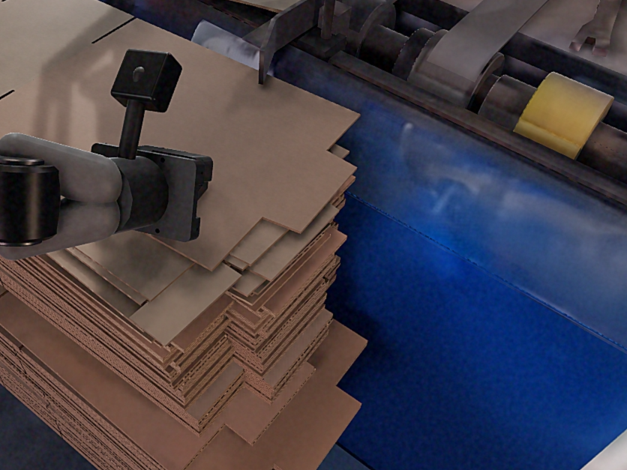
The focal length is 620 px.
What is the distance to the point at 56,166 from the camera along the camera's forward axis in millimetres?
410

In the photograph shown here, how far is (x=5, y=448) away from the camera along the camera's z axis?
3.465 feet

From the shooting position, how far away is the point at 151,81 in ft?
1.501

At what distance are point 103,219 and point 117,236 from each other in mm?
109

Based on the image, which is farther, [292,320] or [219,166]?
[292,320]

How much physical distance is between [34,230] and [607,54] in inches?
29.45

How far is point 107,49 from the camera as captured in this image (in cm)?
72.4

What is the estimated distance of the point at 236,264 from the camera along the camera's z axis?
534 mm

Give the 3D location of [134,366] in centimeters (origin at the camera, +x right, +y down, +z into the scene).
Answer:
(-18.7, 13.7, 64.2)

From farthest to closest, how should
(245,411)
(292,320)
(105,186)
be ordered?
(245,411) → (292,320) → (105,186)

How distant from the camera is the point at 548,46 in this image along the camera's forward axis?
2.740ft

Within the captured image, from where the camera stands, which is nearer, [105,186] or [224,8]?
[105,186]

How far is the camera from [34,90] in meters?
0.662

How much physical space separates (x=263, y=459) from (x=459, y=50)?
55.0cm

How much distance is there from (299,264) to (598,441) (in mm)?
407

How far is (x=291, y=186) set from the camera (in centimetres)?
59.9

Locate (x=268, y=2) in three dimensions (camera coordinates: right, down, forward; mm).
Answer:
(-58, -299, 799)
